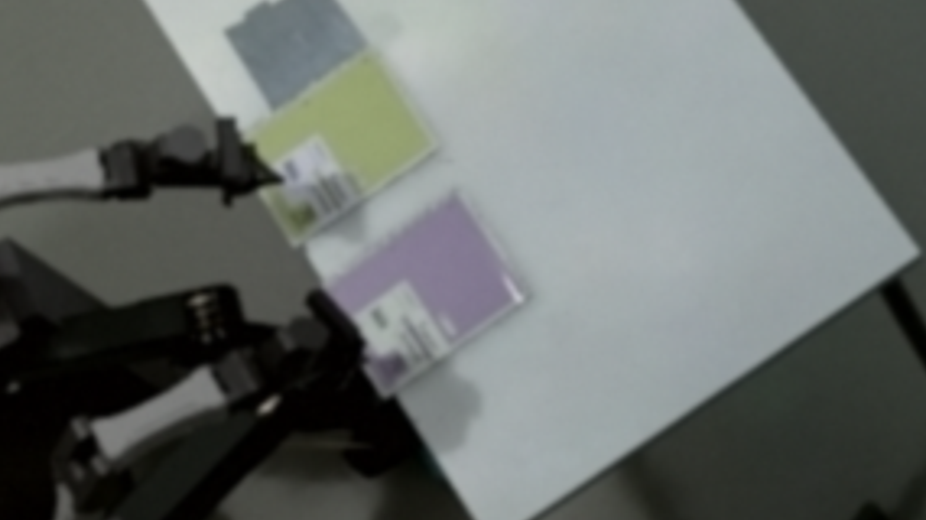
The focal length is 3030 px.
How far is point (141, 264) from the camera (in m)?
5.423
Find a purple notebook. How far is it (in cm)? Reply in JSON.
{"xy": [440, 251], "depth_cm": 442.2}
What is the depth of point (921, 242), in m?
4.935
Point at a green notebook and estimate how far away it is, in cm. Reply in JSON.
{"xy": [359, 151], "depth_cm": 450.7}
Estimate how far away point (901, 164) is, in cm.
497.8
